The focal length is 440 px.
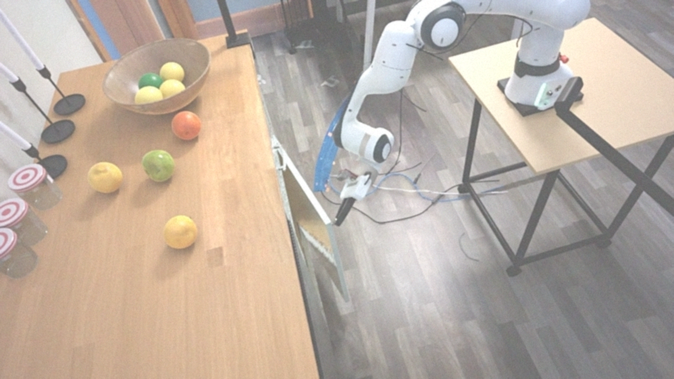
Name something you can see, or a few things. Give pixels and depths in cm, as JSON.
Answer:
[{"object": "glass jar", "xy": [35, 183], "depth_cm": 112.0}, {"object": "yellow fruit", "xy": [183, 229], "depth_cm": 100.8}, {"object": "black candle holder", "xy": [58, 135], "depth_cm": 138.3}]

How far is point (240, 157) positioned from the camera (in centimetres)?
123.1

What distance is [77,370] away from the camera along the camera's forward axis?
893 millimetres

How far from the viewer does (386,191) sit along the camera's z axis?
2.254 meters

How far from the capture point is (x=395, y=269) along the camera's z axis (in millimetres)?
1968

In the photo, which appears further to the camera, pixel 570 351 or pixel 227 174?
pixel 570 351

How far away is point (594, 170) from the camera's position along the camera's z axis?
86.11 inches

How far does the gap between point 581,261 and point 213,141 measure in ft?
5.268

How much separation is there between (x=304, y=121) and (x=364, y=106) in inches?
14.93

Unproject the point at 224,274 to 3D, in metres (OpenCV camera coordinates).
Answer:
(-0.256, 0.193, 0.997)

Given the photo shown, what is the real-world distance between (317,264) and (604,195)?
1.406 metres

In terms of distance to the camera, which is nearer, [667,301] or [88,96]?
[88,96]

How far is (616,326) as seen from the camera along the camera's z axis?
170.3 cm

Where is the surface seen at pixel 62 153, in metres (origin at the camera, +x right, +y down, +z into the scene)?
(-0.837, -0.109, 1.333)

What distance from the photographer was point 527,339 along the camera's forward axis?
170.9 cm

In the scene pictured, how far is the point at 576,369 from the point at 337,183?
1330mm

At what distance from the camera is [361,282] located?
1947 mm

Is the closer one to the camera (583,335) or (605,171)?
(583,335)
